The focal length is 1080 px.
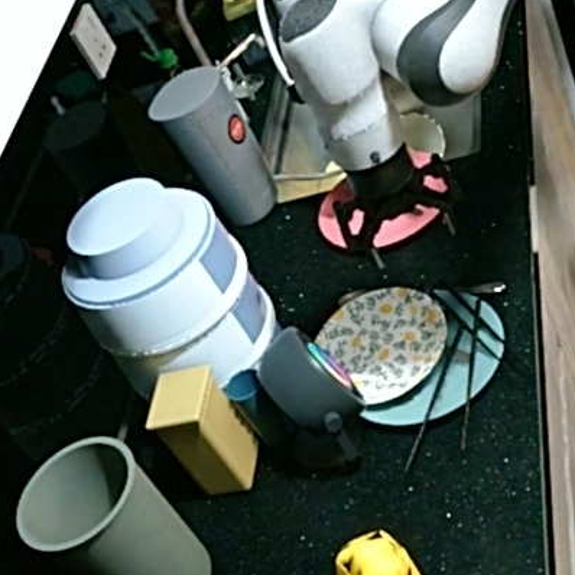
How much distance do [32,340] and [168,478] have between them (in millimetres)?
282

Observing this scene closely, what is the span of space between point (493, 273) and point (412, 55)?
1.887 ft

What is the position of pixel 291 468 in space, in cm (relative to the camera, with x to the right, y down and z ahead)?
(0.5, 24.4, 144.0)

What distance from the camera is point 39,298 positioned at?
144.8 centimetres

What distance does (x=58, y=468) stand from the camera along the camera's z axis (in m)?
1.31

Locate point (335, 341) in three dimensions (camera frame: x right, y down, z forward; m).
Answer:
(0.069, 0.077, 1.531)

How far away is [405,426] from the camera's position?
1410 mm

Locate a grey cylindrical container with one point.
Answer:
[132, 532]

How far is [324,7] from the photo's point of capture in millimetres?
1064

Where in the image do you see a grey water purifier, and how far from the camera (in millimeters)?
[204, 133], 1735 millimeters

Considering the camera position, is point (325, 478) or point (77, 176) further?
point (77, 176)

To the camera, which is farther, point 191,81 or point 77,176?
point 191,81

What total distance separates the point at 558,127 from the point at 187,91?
93.9 centimetres

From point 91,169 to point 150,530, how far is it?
0.62 meters

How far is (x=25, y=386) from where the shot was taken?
54.24 inches

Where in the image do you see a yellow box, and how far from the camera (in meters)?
[198, 428], 1.351 meters

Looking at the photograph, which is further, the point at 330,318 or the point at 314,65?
the point at 330,318

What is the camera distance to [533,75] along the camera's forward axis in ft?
6.84

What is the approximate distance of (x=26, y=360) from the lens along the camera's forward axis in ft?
4.57

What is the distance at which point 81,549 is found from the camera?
3.939 ft
